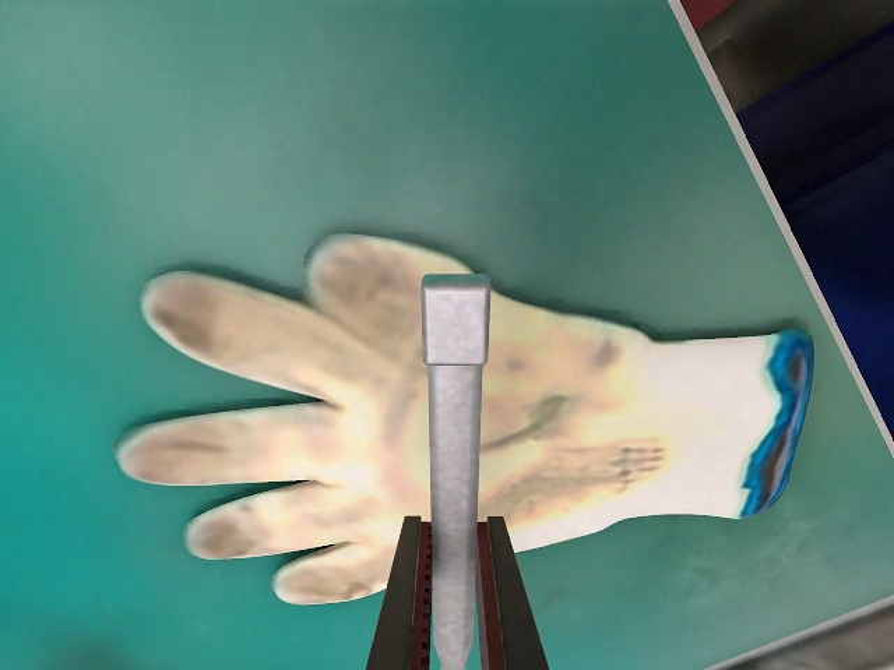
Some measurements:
Aligning the fingers with the white work glove at 214,317, as seen in the wrist camera, takes a vertical move of 0.063 m up.
From where the picture was taken, the white work glove at 214,317 is about 0.165 m away.
Centering the tool tip on the white work glove at 214,317 calls for a sideways translation of 0.070 m left.
